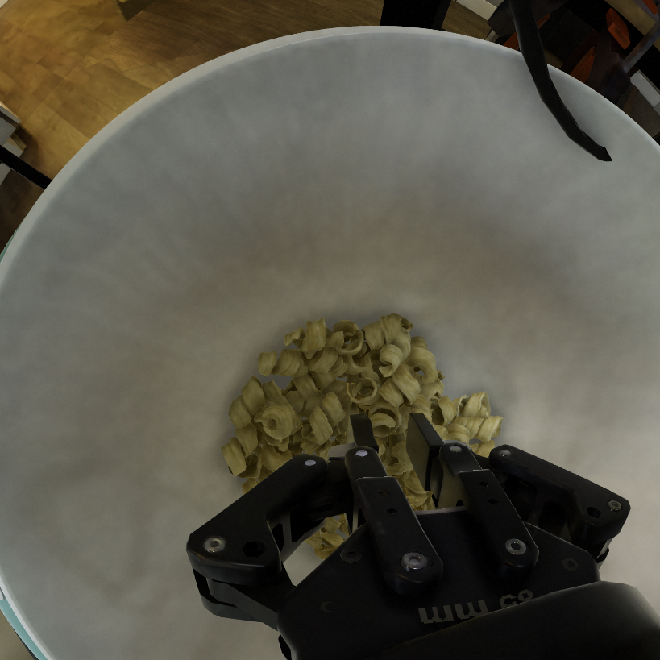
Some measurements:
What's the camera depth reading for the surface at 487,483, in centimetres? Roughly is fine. 9 cm
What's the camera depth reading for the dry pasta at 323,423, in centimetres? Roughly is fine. 18 cm
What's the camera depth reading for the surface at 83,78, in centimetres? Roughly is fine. 101 cm
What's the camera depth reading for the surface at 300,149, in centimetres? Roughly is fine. 9 cm
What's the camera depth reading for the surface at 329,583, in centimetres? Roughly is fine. 6 cm
